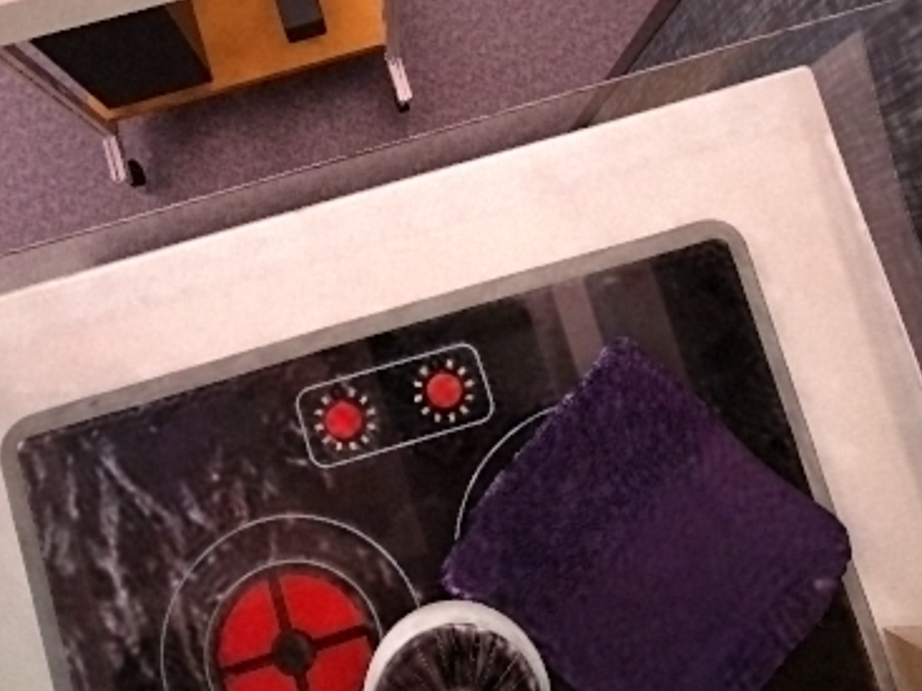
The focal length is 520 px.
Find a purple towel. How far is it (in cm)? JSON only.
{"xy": [692, 541], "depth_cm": 17.5}
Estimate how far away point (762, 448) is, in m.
0.19
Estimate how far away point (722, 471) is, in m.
0.18
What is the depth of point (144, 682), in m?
0.18
